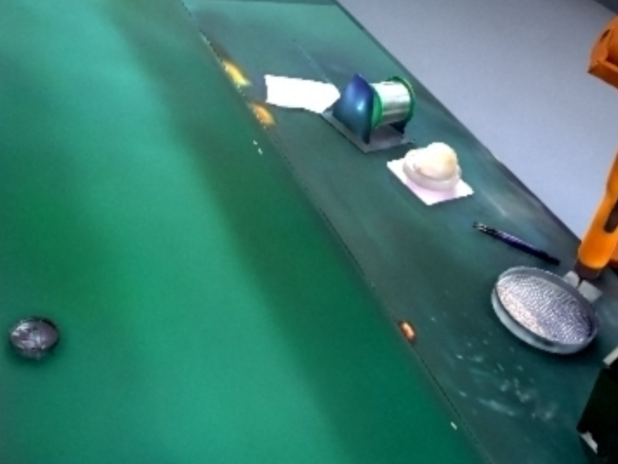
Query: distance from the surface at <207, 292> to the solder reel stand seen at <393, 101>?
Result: That's roughly 41.6 cm.
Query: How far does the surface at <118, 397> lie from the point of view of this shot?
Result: 58.9 cm or so.
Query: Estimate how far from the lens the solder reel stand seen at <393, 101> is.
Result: Roughly 97.1 cm.
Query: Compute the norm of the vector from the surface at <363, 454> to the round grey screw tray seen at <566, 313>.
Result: The distance is about 31.6 cm.
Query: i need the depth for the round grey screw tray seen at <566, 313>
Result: The camera is 78.9 cm from the round grey screw tray seen at <566, 313>.
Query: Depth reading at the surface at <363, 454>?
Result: Its depth is about 60.0 cm.
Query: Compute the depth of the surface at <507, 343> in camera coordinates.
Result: I'd say 74.2 cm.
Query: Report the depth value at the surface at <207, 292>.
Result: Close to 70.1 cm.
